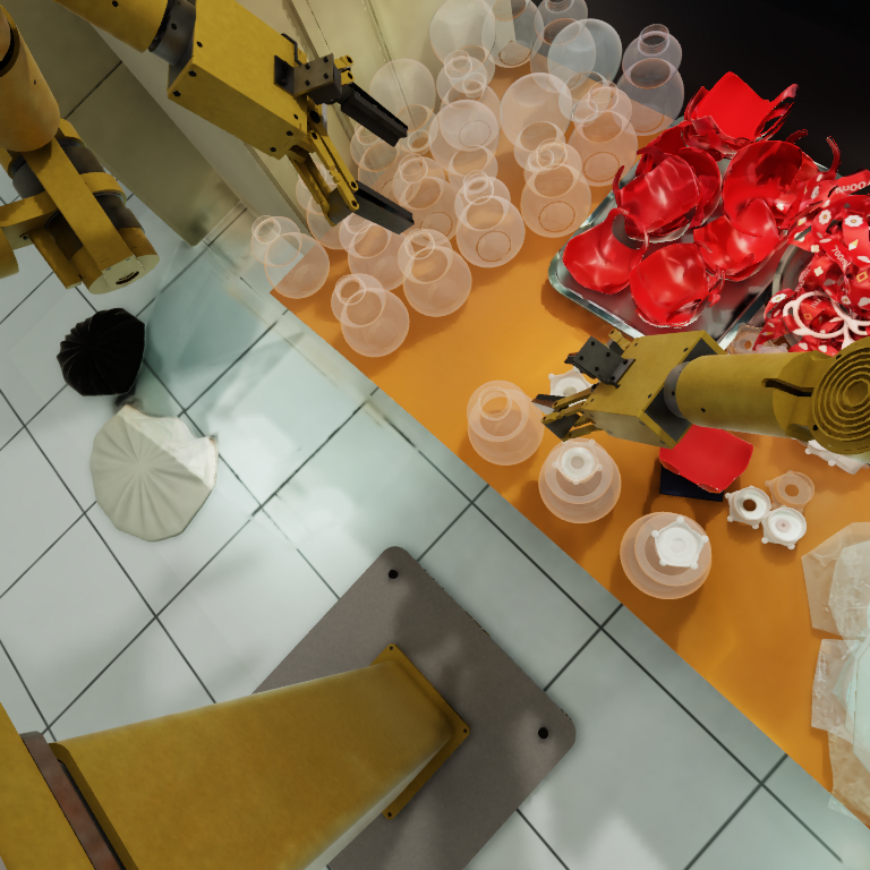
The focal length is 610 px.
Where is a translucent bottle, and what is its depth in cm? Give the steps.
Position in the image: (297, 267)
Opposite edges: (253, 222), (319, 288)
Span in pixels = √((319 − 253)² + (288 − 222)²) = 93 px
True span ≈ 13.5 cm
Distance = focal length × true span / span in pixels = 610 × 13.5 / 93 = 88.5 cm
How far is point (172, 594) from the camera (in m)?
1.22
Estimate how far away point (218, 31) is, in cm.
43.5
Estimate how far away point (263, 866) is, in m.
0.43
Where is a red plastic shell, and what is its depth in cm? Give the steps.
Position in the image: (656, 282)
Opposite edges: (635, 304), (705, 269)
Span in pixels = √((705 − 635)² + (304 − 269)²) = 78 px
True span ≈ 9.4 cm
Distance = focal length × true span / span in pixels = 610 × 9.4 / 78 = 73.5 cm
